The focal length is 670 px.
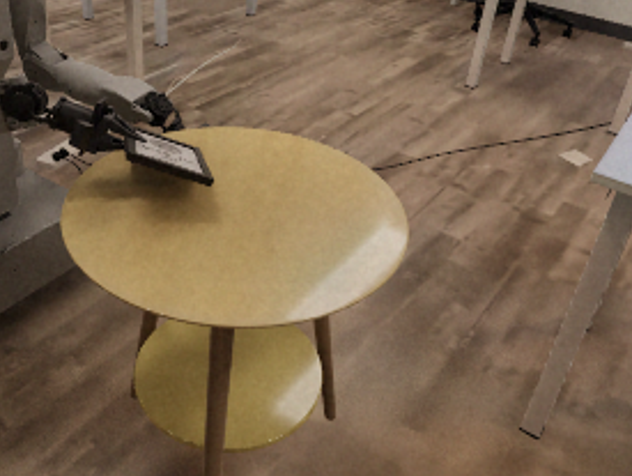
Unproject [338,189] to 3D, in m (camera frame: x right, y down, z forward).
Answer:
(0.043, -0.095, 1.286)

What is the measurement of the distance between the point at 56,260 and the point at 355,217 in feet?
3.577

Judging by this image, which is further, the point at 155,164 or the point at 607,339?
the point at 607,339

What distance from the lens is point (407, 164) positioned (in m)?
2.869

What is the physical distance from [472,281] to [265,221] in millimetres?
1262

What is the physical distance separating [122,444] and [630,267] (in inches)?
71.33

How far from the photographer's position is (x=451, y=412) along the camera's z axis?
181.3 cm

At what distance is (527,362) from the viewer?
199.6 cm

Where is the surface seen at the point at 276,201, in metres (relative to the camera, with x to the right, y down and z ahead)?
(-0.073, -0.069, 1.230)

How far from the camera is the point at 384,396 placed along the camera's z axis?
1.829 metres

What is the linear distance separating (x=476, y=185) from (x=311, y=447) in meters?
1.493

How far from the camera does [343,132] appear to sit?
305.1 centimetres

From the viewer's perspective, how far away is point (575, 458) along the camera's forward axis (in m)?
1.745

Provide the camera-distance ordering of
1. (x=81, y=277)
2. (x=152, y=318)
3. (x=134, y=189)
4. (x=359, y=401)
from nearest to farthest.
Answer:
(x=134, y=189) < (x=152, y=318) < (x=359, y=401) < (x=81, y=277)

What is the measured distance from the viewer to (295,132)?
3001 mm

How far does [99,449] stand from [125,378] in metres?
0.218

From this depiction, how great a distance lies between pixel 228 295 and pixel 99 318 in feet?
3.470

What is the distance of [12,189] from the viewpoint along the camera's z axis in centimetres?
180.3

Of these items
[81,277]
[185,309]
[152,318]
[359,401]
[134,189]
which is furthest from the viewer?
[81,277]

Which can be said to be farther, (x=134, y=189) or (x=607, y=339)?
(x=607, y=339)

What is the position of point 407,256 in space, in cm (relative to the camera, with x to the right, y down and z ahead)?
(31.5, 5.9, 234.0)

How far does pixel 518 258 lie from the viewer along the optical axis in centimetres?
240.2

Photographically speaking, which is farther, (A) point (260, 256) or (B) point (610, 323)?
(B) point (610, 323)
